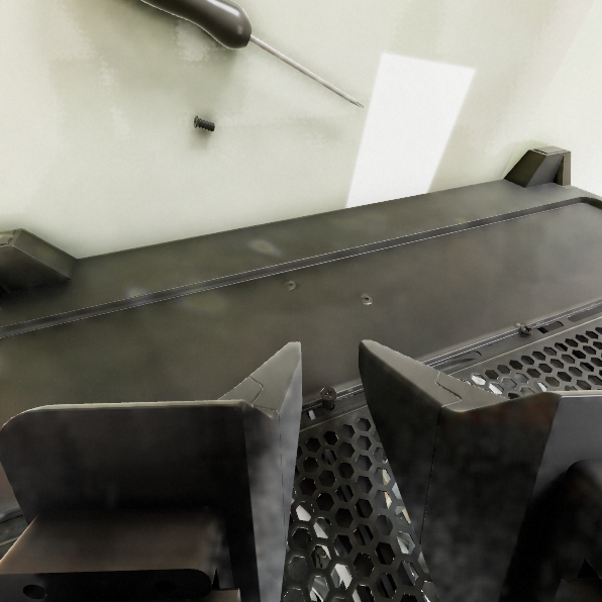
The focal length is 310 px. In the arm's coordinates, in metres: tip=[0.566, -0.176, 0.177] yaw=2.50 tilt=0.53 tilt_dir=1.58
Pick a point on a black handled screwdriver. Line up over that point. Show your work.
Black handled screwdriver: pixel (194, 5)
Spot straight below the gripper: (240, 201)
Offset right in the picture ≈ -0.010 m
Offset up in the picture ≈ 0.092 m
Picture right, in the arm's axes = (cos(yaw), sin(yaw)) = (cos(2.50), sin(2.50)) = (-0.801, 0.598)
Picture up, in the arm's axes = (-sin(yaw), cos(yaw)) = (-0.598, -0.801)
Move = offset right × picture right + offset up × picture up = -0.010 × (-0.801, 0.598) + 0.092 × (-0.598, -0.801) = (-0.047, -0.080) m
New position = tip + move = (0.566, -0.176) + (-0.047, -0.080) = (0.519, -0.256) m
Length of the move = √((-0.047)² + (-0.080)²) = 0.093 m
Lined up to begin with (within 0.02 m)? 0.093 ≥ 0.02, so no
